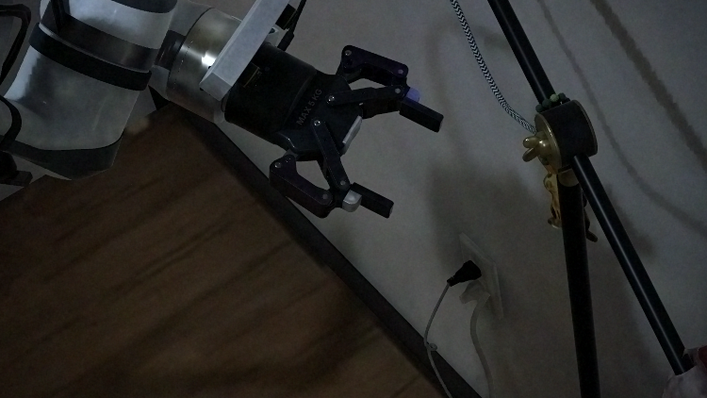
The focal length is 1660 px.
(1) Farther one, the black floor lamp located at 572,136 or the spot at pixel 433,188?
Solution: The spot at pixel 433,188, by depth.
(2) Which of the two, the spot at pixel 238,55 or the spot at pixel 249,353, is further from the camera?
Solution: The farther one is the spot at pixel 249,353.
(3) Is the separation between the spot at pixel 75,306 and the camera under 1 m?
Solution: no
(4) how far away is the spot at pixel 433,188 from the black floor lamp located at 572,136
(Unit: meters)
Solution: 0.95 m or so.
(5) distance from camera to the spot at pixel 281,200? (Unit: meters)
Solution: It's 2.88 m away.
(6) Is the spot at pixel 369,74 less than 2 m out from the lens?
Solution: yes
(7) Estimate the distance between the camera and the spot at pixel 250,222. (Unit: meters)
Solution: It's 2.95 m away.
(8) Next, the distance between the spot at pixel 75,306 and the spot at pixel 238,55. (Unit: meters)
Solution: Straight line: 1.65 m.
